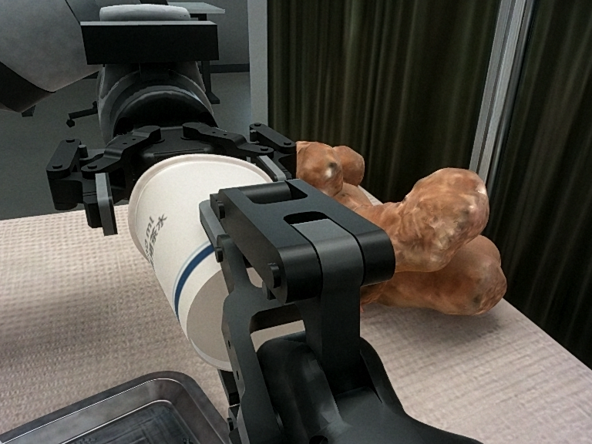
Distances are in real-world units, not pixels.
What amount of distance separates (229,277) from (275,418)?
45 mm

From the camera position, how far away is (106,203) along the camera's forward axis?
0.835 ft

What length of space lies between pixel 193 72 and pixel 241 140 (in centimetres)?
10.8

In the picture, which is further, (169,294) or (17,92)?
(17,92)

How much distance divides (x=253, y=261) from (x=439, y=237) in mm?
347

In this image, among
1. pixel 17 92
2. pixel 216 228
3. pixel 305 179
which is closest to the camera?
pixel 216 228

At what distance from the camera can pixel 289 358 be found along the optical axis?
0.112 meters

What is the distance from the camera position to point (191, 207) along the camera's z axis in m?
0.207

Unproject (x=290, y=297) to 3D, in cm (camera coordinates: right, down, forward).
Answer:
(-0.1, 1.5, 9.8)

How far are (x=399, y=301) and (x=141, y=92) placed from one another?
0.343 m

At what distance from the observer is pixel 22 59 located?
0.401 metres

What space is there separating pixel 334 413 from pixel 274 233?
3.9 cm

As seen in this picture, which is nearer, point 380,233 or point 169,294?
point 380,233

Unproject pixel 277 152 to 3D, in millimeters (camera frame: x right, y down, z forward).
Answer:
(-12, -46, 332)

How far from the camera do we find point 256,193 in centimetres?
14.2

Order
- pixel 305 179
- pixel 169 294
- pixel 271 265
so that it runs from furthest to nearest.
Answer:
pixel 305 179
pixel 169 294
pixel 271 265

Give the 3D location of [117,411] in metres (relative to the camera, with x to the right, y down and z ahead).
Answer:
(-0.151, 0.161, 0.434)

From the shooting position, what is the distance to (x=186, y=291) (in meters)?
0.181

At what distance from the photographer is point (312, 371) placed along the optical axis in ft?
0.348

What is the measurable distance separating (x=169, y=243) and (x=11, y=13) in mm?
297

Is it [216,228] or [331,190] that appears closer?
[216,228]

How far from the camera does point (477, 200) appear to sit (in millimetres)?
446

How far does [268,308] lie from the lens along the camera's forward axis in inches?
5.54
